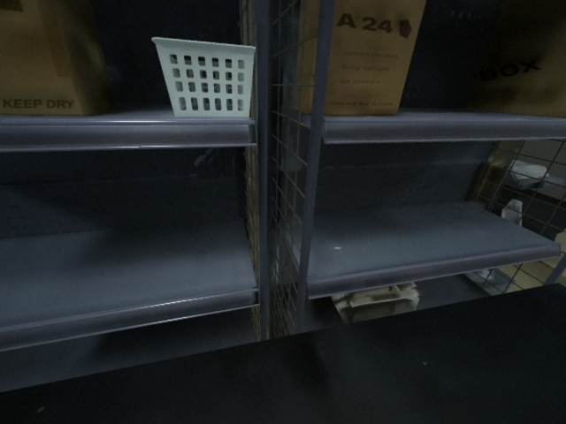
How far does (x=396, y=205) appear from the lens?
774 millimetres

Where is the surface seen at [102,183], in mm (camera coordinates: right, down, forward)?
(-439, -70, 582)

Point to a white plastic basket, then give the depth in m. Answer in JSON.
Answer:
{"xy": [213, 50], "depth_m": 0.304}

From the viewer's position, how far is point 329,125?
332 mm

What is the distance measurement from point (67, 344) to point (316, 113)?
0.835 meters

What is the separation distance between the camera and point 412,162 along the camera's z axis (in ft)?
2.336

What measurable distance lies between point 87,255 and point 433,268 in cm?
77.7

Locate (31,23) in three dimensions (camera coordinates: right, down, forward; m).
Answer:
(-0.278, -0.209, 0.266)

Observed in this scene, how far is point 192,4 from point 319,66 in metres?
0.386

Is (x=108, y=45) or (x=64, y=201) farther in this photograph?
(x=64, y=201)

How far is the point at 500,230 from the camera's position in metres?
0.676

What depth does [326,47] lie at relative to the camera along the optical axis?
267 mm

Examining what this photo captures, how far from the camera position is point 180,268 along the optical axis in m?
0.508

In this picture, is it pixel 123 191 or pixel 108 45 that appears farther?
pixel 123 191

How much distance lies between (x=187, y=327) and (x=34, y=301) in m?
0.354

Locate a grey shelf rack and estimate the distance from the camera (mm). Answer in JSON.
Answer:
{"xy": [441, 147], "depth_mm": 711}

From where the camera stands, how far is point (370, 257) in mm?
551

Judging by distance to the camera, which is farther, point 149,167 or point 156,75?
point 149,167

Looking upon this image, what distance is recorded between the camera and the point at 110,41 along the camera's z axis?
0.470 m
